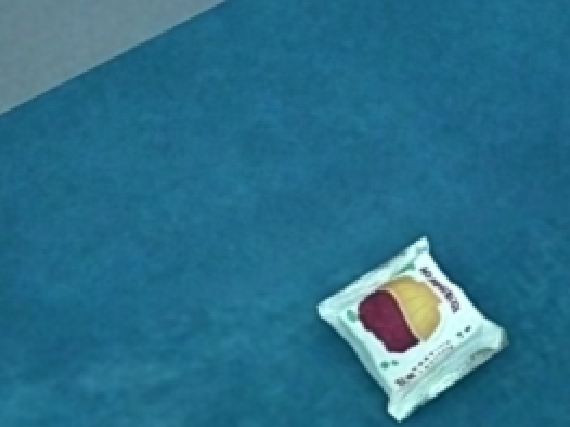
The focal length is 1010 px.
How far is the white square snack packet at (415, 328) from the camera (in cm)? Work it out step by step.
True size ≈ 10.3 cm
Endpoints: (373, 268), (454, 383)
Size in the image = √((454 - 373)² + (383 - 268)²) = 141 px
Distance = focal length × true size / size in the image = 1010 × 10.3 / 141 = 73.8 cm
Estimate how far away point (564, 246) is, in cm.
77.3
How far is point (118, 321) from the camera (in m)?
0.718
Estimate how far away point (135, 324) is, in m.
0.718
